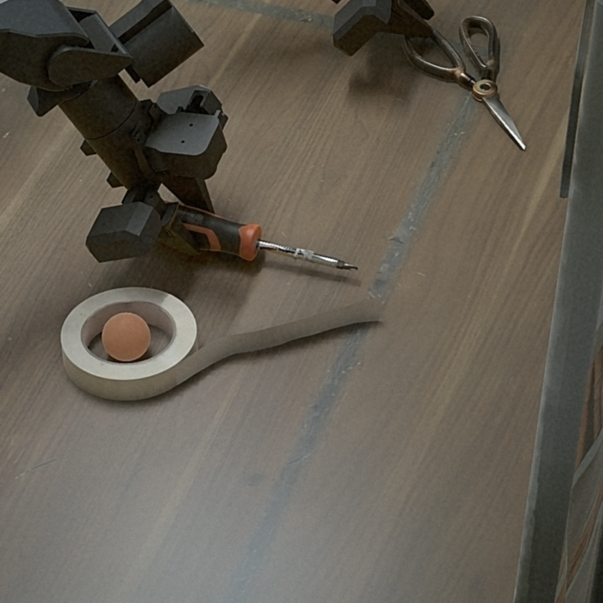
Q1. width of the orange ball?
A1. 0.04 meters

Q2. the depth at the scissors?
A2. 2.31 meters

